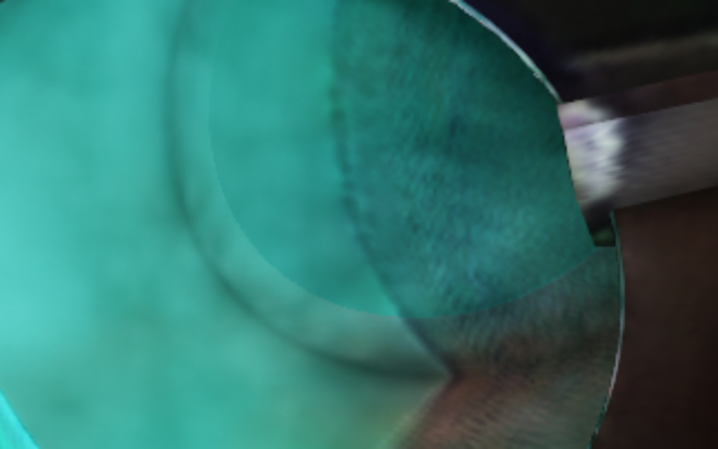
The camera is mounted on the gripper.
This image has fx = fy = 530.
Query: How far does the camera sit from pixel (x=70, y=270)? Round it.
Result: roughly 17 centimeters
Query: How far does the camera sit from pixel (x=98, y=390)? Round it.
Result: roughly 15 centimeters
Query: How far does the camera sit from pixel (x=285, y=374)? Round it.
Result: roughly 20 centimeters
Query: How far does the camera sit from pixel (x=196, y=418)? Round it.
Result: roughly 17 centimeters
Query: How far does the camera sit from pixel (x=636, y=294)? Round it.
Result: roughly 13 centimeters
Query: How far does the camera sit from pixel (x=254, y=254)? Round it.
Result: roughly 22 centimeters
